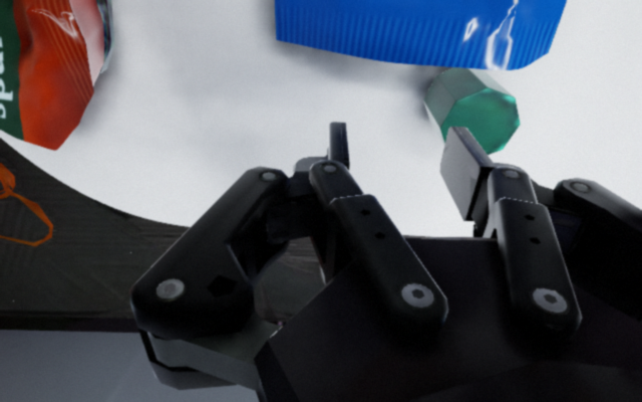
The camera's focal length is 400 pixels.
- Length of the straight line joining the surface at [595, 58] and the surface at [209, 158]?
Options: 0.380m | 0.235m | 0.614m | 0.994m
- 0.235m
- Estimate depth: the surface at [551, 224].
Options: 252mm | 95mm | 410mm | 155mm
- 95mm
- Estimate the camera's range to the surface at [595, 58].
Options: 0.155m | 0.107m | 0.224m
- 0.224m
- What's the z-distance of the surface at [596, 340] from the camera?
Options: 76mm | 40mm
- 76mm
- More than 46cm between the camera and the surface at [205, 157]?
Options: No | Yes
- No
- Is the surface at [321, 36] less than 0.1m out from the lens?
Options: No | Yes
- No
